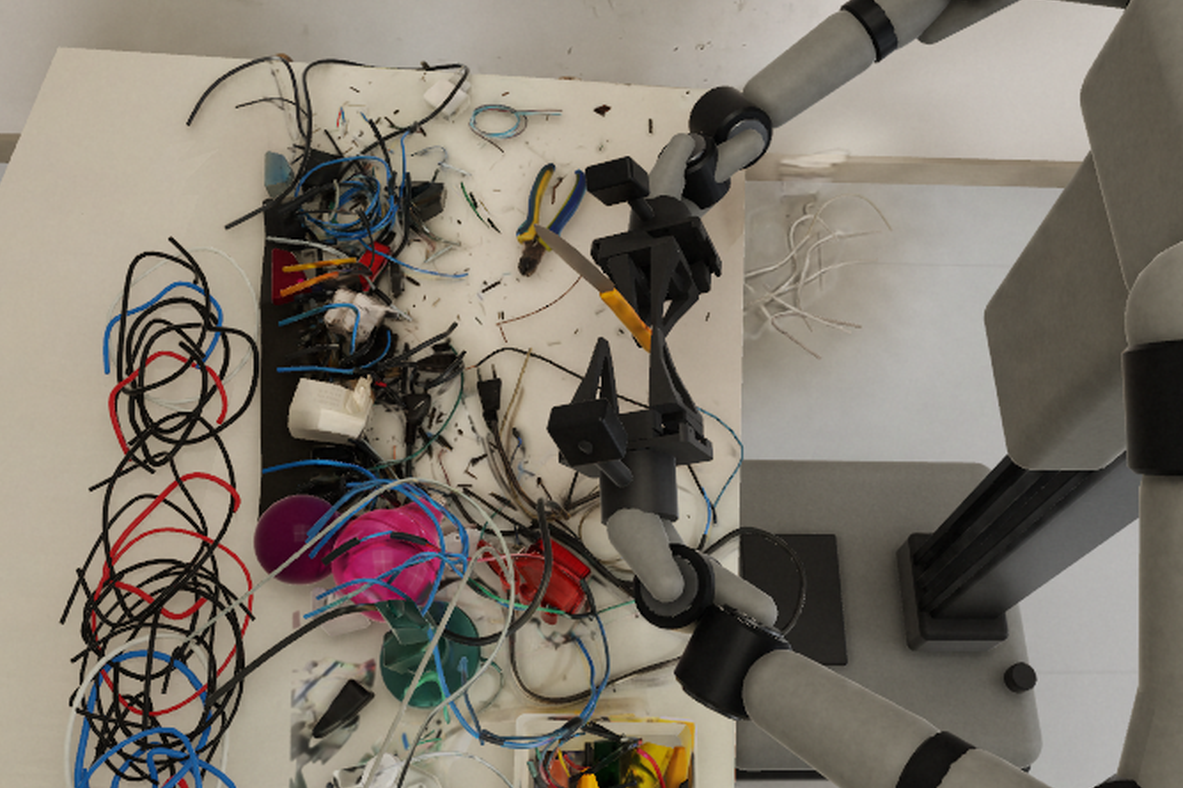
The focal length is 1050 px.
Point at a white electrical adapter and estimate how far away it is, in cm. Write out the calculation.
Pixel: (320, 403)
Edge pixels: (289, 413), (374, 409)
Size in pixels = sqrt((374 - 289)^2 + (413 - 409)^2) = 85 px
Actual size: about 7.8 cm
Depth = focal length * actual size / size in pixels = 1050 * 7.8 / 85 = 96.4 cm
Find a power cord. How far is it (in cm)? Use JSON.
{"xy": [488, 394], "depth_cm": 105.6}
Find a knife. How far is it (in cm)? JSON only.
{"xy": [625, 316], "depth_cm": 82.6}
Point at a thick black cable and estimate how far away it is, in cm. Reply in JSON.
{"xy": [235, 680], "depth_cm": 88.6}
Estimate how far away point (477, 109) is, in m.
1.227
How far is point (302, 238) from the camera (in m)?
1.124
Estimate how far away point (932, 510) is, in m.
1.667
